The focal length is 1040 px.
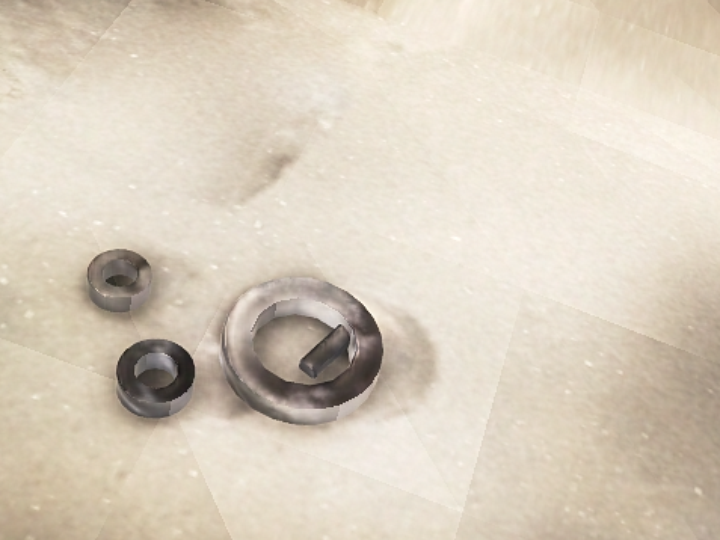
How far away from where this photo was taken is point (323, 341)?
16.65 inches

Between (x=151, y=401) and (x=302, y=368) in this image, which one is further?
(x=302, y=368)

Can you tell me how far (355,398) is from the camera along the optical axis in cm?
40.4

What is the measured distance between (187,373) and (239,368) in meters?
0.020

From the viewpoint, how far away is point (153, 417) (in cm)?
39.2

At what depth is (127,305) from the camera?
1.376 feet

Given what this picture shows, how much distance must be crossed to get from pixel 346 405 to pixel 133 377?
8.2 cm

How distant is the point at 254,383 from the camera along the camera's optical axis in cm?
39.7

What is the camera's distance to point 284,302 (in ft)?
1.403

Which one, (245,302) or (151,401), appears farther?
(245,302)

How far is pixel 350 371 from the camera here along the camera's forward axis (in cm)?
40.9

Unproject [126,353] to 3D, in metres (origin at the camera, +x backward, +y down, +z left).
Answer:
(-0.395, 0.032, 0.089)

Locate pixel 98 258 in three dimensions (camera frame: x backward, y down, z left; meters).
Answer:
(-0.424, -0.005, 0.107)

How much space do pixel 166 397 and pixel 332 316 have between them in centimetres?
8.1

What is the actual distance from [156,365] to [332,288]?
0.080 m

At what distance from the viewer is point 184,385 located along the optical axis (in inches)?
15.41
